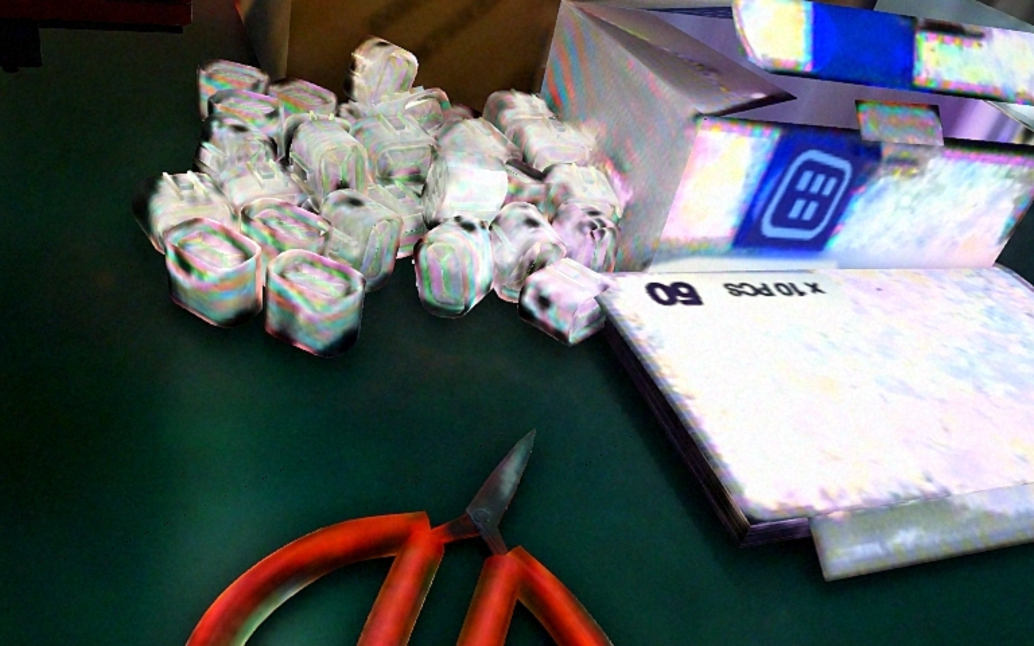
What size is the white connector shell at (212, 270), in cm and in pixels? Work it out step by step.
Actual size ≈ 3.4 cm
Edge pixels: (210, 219), (215, 325)
Size in the image = √((215 − 210)² + (325 − 219)²) = 106 px
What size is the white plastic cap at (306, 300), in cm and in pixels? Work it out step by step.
Actual size ≈ 3.1 cm
Edge pixels: (265, 284), (360, 322)
Size in the image = √((360 − 265)² + (322 − 284)²) = 102 px
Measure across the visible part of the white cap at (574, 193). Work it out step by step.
Actual size ≈ 2.6 cm
Edge pixels: (549, 194), (613, 193)
Size in the image = √((613 − 549)² + (194 − 193)²) = 64 px
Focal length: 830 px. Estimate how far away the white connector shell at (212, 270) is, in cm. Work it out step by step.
Distance from the camera = focal length × actual size ÷ size in the image = 830 × 3.4 ÷ 106 = 26.6 cm
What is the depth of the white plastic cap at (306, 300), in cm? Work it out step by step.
Distance from the camera = focal length × actual size ÷ size in the image = 830 × 3.1 ÷ 102 = 25.2 cm
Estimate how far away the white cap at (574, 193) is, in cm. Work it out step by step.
Distance from the camera = focal length × actual size ÷ size in the image = 830 × 2.6 ÷ 64 = 33.7 cm
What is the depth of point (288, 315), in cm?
25.3
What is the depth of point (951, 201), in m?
0.336
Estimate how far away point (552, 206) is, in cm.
31.4
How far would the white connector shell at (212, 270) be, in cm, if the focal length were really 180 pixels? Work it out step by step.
Distance from the camera = focal length × actual size ÷ size in the image = 180 × 3.4 ÷ 106 = 5.8 cm
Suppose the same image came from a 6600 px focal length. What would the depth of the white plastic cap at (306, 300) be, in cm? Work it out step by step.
Distance from the camera = focal length × actual size ÷ size in the image = 6600 × 3.1 ÷ 102 = 200.6 cm
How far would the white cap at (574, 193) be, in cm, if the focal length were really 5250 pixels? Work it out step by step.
Distance from the camera = focal length × actual size ÷ size in the image = 5250 × 2.6 ÷ 64 = 213.3 cm
